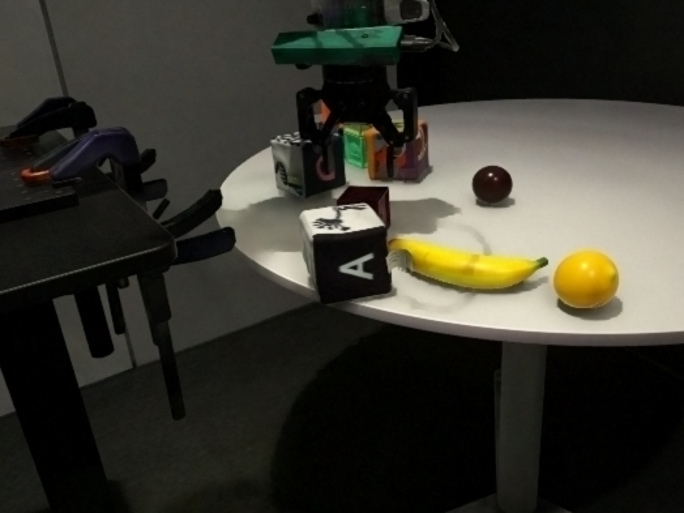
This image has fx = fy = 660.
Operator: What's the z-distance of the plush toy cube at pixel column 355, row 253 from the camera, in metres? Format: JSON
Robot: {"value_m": 0.66}
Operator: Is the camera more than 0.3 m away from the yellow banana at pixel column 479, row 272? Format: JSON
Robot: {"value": true}
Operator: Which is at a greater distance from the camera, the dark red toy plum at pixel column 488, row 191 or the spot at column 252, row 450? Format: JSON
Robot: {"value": "spot at column 252, row 450"}
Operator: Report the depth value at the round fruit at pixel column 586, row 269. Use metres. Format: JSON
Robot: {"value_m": 0.60}
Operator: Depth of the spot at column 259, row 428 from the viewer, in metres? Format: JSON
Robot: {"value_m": 1.64}
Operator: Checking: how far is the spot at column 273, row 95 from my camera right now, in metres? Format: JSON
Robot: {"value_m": 1.88}
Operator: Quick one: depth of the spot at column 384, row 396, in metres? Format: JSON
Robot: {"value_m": 1.72}
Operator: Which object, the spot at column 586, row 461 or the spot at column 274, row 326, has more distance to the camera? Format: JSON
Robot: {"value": "spot at column 274, row 326"}
